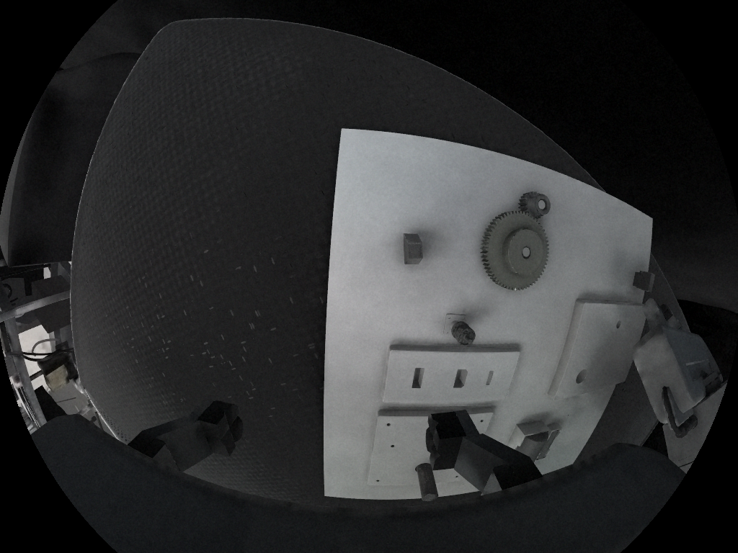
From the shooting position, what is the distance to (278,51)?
15.7 centimetres

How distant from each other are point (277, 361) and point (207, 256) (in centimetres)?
10.7

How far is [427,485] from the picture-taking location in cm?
18.1

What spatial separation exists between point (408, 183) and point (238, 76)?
7.24 inches

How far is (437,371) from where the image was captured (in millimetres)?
191

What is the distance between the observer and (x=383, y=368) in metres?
0.199

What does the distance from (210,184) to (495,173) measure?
9.09 inches

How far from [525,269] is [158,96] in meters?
0.384

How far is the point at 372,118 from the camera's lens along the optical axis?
0.172 metres

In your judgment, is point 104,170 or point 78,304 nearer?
point 104,170

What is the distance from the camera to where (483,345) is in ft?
0.646

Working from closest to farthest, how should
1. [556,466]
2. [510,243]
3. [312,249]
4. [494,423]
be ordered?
[510,243] < [312,249] < [494,423] < [556,466]

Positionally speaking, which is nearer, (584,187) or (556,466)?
(584,187)

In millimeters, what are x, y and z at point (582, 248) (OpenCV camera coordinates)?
(202, -27, 184)

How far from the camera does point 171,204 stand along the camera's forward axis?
0.588 ft

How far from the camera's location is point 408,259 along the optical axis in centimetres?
16.0

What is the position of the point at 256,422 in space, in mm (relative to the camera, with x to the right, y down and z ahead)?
(-114, 149, 216)
